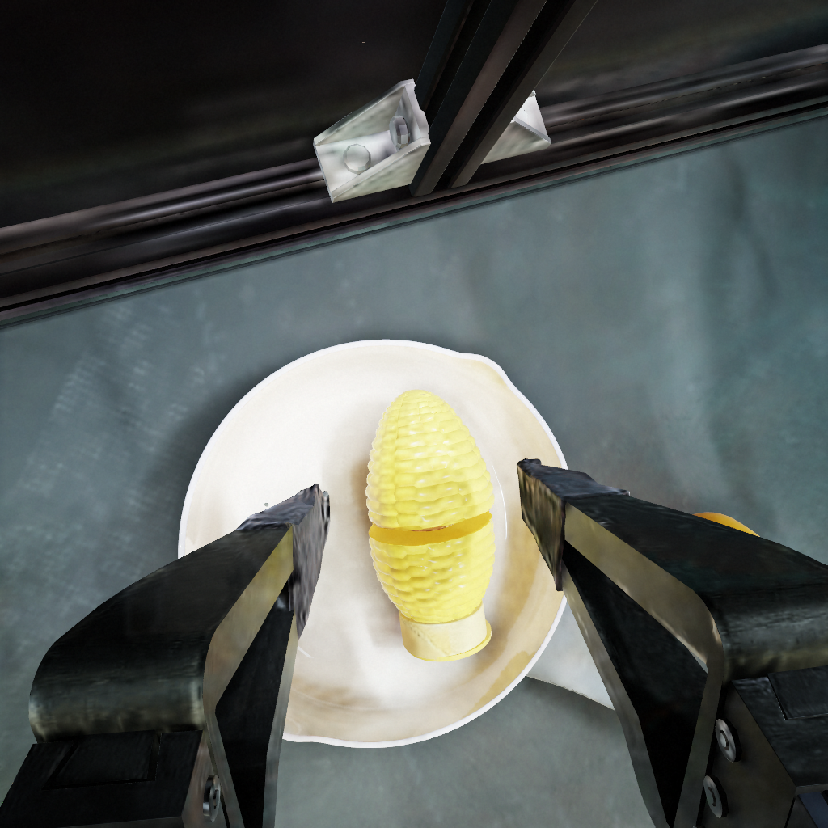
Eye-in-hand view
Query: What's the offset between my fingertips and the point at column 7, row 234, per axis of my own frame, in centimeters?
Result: 11.2 cm left, 5.1 cm up and 5.9 cm forward from the fingertips.
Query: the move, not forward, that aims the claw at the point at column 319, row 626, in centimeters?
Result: The move is 3.1 cm left and 6.6 cm down.
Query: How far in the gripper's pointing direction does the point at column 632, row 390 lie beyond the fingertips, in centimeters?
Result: Approx. 7.6 cm.
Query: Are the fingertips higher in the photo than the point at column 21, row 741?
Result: Yes.
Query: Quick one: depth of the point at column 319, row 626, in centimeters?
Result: 20.2 cm from the camera.
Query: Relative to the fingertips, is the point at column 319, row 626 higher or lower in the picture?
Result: In the picture, the point at column 319, row 626 appears lower than the fingertips.
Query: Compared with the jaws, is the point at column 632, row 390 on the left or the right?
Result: From what I can see, right.
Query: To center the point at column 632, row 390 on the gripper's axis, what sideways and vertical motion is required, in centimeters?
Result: To center the point at column 632, row 390 on the tool axis, the gripper moves 8.7 cm right and 1.4 cm down.
